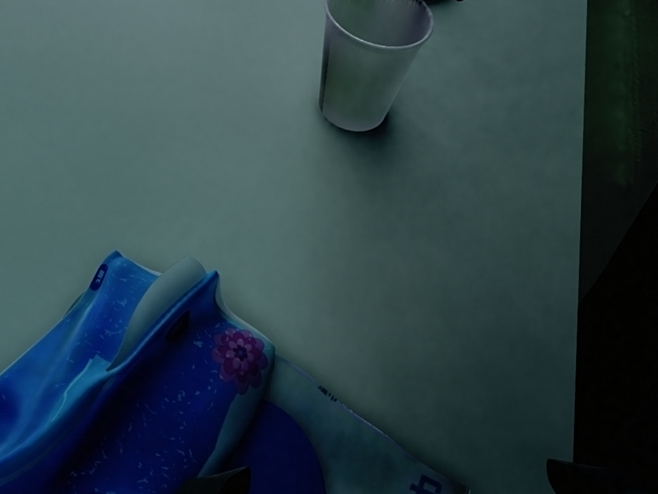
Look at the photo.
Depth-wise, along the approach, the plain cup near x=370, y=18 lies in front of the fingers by twenty centimetres.
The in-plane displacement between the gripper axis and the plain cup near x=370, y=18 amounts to one centimetre left and twenty-five centimetres up.
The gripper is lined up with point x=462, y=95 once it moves seven centimetres right and twenty-one centimetres up.
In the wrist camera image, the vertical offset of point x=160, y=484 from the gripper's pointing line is two centimetres down.
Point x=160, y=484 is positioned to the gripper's left.
